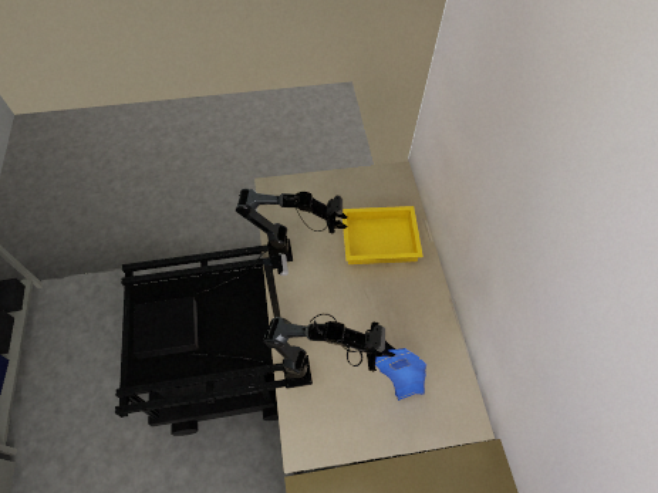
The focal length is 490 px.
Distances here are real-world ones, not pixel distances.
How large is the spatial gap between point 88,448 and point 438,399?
1.895 metres

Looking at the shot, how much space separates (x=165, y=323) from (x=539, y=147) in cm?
161.6

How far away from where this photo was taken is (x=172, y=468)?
8.374 feet

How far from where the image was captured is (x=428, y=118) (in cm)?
228.4

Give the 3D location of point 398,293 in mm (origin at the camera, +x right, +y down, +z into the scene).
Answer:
(325, 219, 2273)

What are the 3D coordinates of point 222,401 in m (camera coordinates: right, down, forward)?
(-0.550, 0.799, 2.491)

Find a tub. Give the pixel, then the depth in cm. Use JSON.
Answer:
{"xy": [381, 226], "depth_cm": 245.6}

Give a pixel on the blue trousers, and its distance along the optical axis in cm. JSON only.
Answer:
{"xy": [411, 371], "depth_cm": 180.1}

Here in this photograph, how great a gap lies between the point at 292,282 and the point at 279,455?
1.005 metres

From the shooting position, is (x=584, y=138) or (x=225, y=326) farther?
(x=225, y=326)

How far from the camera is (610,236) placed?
45.56 inches

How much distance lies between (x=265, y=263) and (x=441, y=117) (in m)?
1.014

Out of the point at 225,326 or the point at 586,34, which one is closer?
the point at 586,34

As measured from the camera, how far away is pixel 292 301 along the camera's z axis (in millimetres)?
2240

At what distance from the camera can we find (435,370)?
2.092 m

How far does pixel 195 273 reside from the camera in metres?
2.290

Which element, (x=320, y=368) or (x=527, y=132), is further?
(x=320, y=368)

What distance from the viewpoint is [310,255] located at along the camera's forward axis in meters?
2.368

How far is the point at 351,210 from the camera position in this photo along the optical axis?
241.7 cm
